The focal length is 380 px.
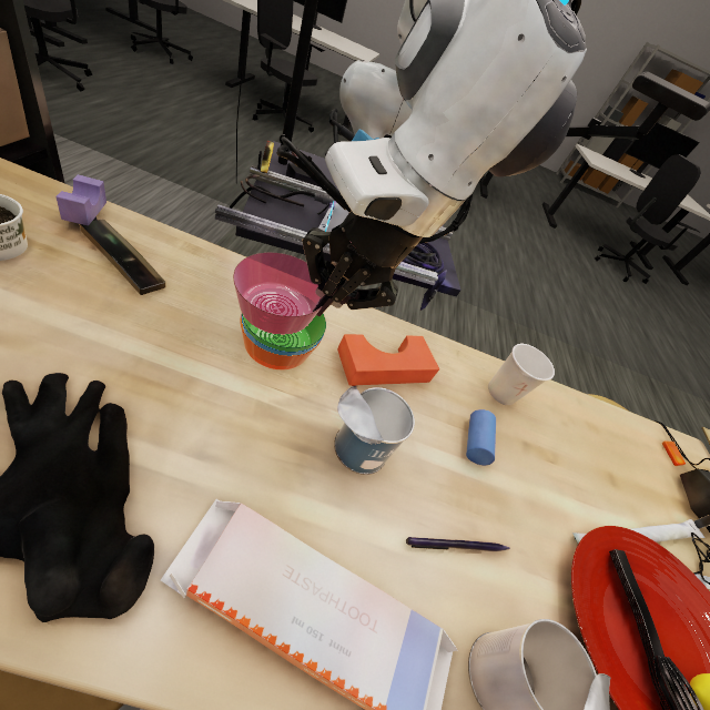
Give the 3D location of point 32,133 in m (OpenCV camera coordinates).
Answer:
(-0.938, -0.644, 1.112)

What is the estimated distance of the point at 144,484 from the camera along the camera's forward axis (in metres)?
0.40

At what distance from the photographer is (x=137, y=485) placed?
0.40 meters

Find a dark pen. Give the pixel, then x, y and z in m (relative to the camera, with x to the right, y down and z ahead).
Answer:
[445,544], at (0.108, 0.226, 0.456)

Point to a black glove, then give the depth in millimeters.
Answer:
(44,530), 317 millimeters

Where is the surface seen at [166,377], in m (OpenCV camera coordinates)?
(-0.242, 0.029, 0.491)

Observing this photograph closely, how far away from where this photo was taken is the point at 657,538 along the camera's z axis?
571 mm

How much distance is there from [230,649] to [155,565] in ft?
0.33

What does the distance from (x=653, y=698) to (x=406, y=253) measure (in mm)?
565

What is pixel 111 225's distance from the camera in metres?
0.64

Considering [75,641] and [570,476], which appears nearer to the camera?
[75,641]

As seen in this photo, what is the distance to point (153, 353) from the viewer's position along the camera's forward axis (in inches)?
20.01

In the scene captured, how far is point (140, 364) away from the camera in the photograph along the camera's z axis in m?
0.49

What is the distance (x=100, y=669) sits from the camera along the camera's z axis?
0.30 m

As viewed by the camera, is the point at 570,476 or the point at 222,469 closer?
the point at 222,469

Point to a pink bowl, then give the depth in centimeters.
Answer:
(262, 292), 53.0 centimeters

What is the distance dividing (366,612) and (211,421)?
0.894ft

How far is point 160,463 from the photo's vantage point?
1.380 feet

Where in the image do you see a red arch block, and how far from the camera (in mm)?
[412, 351], 628 mm

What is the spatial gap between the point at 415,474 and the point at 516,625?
19.6 cm

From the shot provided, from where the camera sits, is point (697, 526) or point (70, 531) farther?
point (697, 526)
